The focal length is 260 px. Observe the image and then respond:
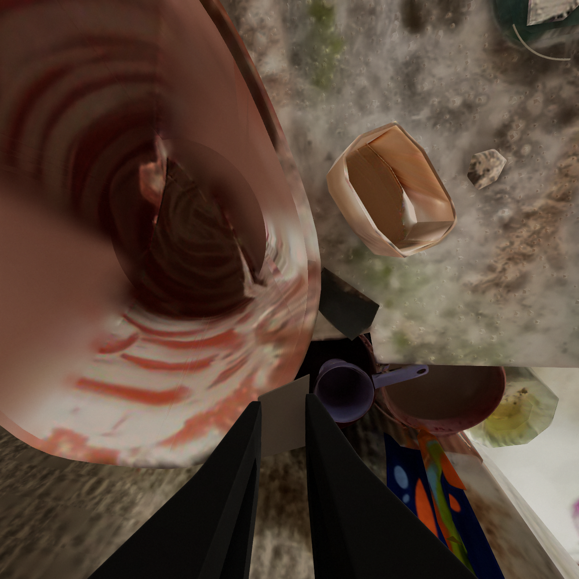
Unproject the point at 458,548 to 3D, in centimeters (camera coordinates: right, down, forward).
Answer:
(28.8, 44.2, 44.7)

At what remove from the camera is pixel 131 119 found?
222mm

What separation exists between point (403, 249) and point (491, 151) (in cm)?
13.7

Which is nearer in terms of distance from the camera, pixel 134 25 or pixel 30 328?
pixel 134 25

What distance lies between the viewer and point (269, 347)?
155 millimetres

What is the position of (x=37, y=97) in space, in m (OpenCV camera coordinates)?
(-0.165, -0.126, 0.172)

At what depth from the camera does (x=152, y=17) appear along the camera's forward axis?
5.06 inches

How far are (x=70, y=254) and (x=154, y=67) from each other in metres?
0.169

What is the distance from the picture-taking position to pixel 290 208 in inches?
4.55

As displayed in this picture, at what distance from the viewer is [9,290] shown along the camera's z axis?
0.180m

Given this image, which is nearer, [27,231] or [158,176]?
[27,231]

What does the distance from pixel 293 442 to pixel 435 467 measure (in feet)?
2.260

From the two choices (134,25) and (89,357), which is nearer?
(134,25)

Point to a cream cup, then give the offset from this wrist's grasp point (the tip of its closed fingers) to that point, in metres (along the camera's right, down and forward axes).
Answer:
(384,193), offset (0.098, -0.135, 0.180)

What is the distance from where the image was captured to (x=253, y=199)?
259 mm

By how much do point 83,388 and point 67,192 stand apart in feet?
0.540

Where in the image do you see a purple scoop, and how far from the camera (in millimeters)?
[351,395], 716 millimeters

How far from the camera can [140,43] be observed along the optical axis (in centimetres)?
15.1

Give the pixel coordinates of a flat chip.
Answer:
(283, 434)

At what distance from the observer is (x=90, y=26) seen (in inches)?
5.81
